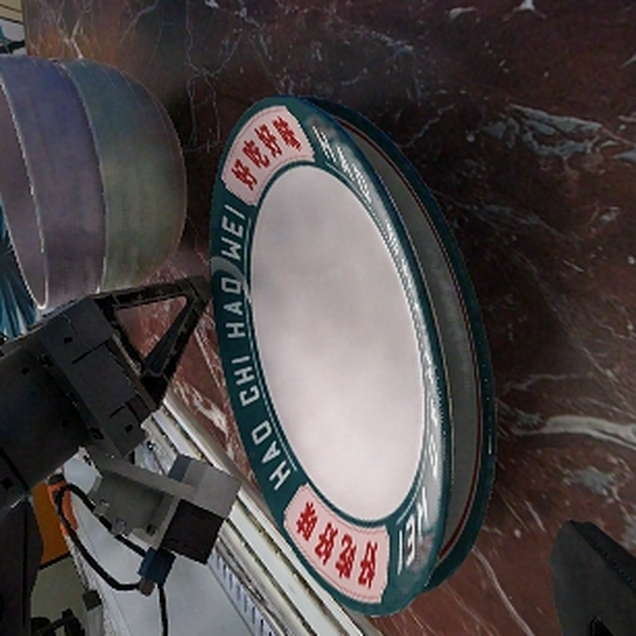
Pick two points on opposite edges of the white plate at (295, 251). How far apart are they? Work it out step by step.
Actual size: about 18.3 cm
Edge pixels: (279, 95), (383, 614)
Apparent size = sqrt((383 - 279)^2 + (614 - 95)^2) = 529 px
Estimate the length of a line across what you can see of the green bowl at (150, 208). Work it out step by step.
Actual size: about 12.7 cm
Edge pixels: (106, 64), (151, 275)
Apparent size = sqrt((151 - 106)^2 + (275 - 64)^2) = 216 px
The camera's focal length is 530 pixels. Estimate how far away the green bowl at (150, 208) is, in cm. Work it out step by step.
Depth = focal length * actual size / apparent size = 530 * 12.7 / 216 = 31.2 cm
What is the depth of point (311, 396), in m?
0.25
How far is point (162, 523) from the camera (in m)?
0.26
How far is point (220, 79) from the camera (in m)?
0.30
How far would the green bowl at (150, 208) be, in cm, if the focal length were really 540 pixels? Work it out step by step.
Depth = focal length * actual size / apparent size = 540 * 12.7 / 216 = 31.8 cm
